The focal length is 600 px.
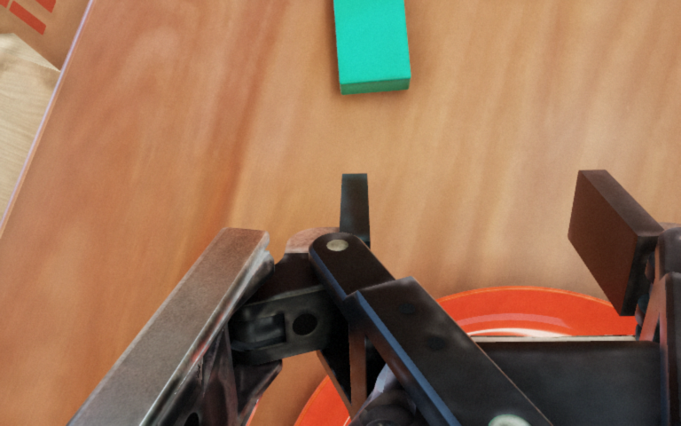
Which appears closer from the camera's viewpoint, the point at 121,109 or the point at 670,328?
the point at 670,328

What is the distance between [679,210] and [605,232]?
0.126 metres

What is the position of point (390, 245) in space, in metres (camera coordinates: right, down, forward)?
(0.021, 0.013, 0.248)

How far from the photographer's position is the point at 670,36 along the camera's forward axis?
258 mm

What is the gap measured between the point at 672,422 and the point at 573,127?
0.198 metres

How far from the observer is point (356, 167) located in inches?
10.01

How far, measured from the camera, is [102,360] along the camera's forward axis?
0.246m

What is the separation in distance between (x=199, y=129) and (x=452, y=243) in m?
0.118

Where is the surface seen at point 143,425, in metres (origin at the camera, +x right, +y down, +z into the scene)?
(-0.025, 0.027, 0.076)

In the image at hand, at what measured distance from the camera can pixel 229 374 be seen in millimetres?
106

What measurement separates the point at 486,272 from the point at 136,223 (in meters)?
0.147

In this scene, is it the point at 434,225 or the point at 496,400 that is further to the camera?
the point at 434,225

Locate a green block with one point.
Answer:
(379, 59)

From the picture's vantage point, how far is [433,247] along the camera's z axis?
0.811 feet

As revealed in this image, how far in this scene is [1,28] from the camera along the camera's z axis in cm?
26.1

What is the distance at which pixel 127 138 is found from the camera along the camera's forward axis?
0.261 metres

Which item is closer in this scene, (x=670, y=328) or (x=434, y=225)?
(x=670, y=328)

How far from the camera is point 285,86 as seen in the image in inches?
10.31
